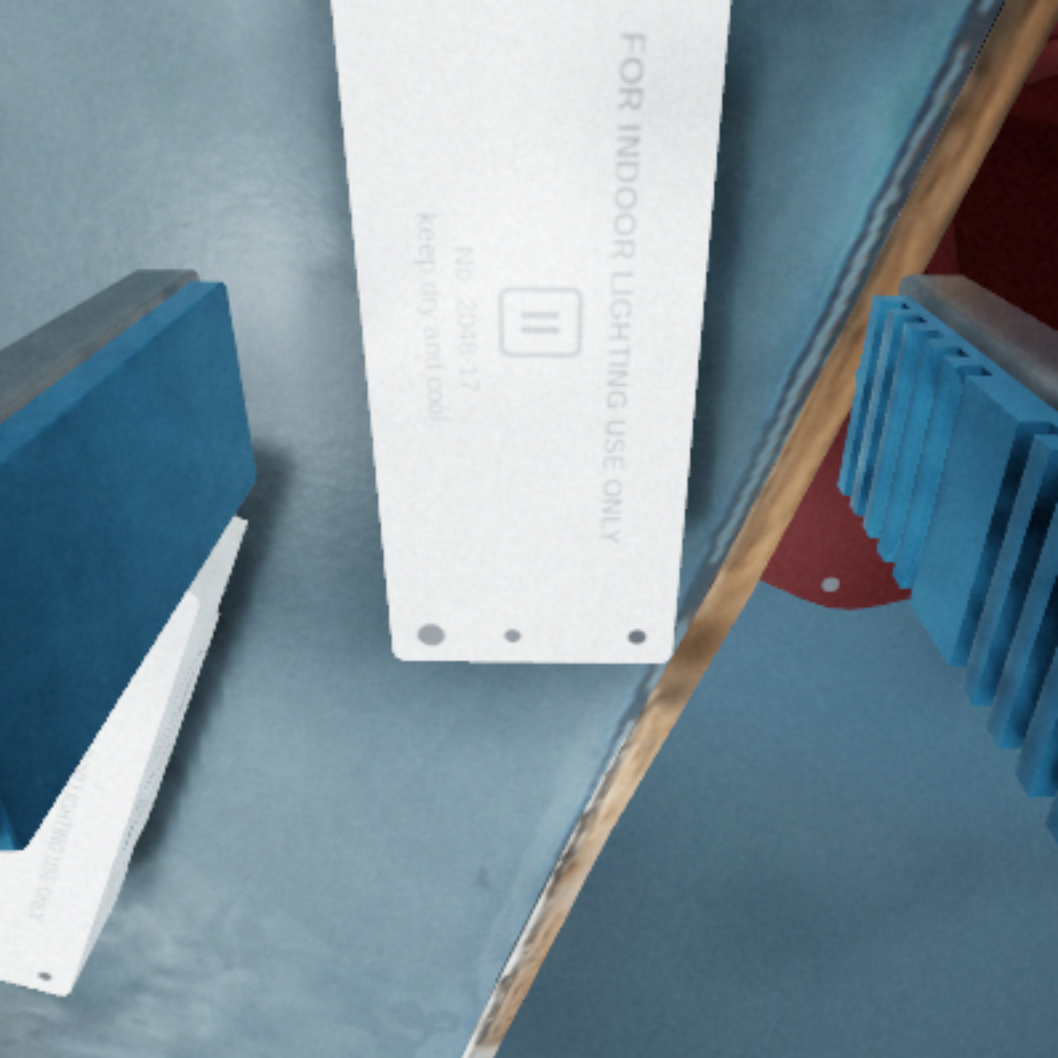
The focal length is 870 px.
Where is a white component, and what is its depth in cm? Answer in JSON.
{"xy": [531, 515], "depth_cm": 10.7}
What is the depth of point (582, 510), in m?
0.106
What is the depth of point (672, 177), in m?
0.088
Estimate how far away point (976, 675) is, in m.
0.061
